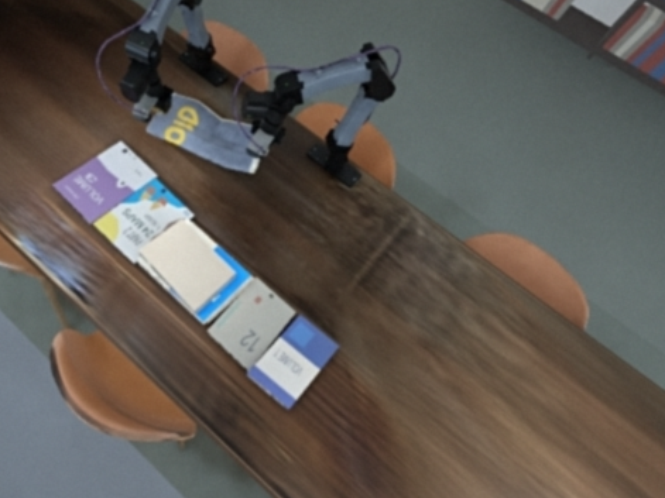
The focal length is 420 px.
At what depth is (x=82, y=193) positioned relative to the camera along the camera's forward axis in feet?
3.92

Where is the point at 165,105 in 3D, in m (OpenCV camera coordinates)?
(-0.495, -0.430, 1.210)

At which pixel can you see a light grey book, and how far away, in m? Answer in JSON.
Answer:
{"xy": [252, 333], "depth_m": 1.148}

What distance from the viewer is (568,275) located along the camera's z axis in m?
1.49

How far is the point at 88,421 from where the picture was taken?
930 mm

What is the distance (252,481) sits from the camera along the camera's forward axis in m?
1.65

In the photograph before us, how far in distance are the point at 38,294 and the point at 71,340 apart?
33.88 inches

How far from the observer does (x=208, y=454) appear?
164.1 cm

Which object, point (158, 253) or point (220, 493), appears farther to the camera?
point (220, 493)

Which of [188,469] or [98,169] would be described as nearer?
[98,169]

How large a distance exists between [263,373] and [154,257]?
427mm

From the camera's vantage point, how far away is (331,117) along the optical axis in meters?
1.60

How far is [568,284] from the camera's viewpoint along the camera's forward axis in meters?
1.49

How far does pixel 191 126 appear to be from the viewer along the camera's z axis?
51.54 inches

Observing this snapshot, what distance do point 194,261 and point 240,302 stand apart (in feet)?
0.58

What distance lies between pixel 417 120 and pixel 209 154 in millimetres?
1787

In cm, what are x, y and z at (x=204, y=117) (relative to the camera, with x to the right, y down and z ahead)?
(-41.8, -42.8, 134.1)

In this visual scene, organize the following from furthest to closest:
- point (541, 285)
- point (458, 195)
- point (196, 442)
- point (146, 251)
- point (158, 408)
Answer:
point (458, 195), point (196, 442), point (541, 285), point (158, 408), point (146, 251)
